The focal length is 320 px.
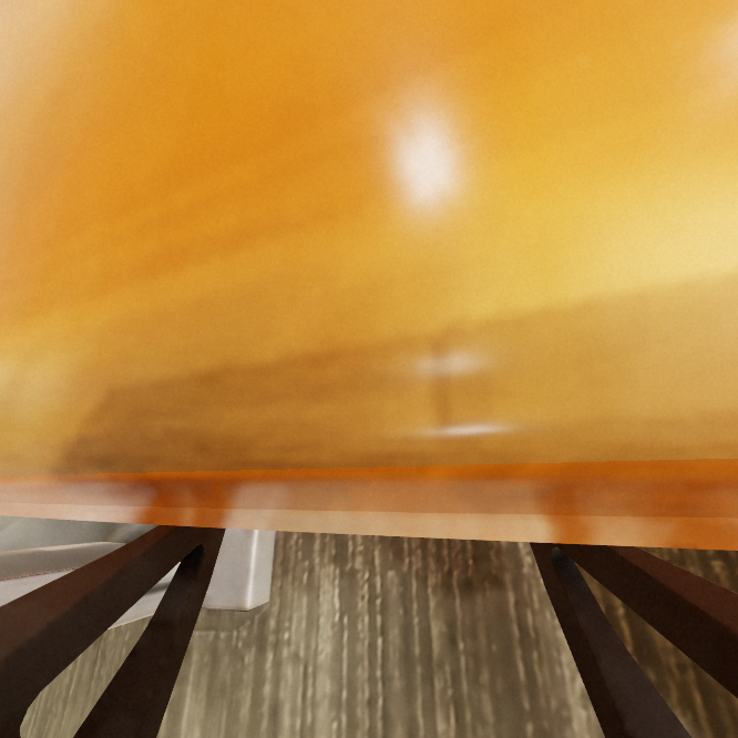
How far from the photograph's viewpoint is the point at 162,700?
71mm

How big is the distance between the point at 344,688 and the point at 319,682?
28 millimetres

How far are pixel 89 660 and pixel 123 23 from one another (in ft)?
2.293

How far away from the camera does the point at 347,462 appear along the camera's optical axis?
0.070 feet

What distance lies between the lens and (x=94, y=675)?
41.2cm

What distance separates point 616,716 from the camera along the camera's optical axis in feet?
0.226

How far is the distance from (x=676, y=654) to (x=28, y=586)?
1.652 ft

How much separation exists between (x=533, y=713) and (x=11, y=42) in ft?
1.611

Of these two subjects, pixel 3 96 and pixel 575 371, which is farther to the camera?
pixel 3 96

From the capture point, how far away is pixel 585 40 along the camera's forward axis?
2.2cm

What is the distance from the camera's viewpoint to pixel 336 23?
0.033 meters

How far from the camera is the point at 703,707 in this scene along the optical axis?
246 millimetres

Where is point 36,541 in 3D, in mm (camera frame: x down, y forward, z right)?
(266, 460, -512)

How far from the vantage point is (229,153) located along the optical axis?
0.107 feet

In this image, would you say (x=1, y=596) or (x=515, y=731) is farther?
(x=515, y=731)

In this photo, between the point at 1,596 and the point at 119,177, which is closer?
the point at 119,177

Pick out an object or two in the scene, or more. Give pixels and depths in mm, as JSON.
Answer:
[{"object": "orange box", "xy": [575, 532], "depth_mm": 32}]

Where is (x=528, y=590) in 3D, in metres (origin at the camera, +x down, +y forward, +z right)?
(0.211, 0.305, 0.150)
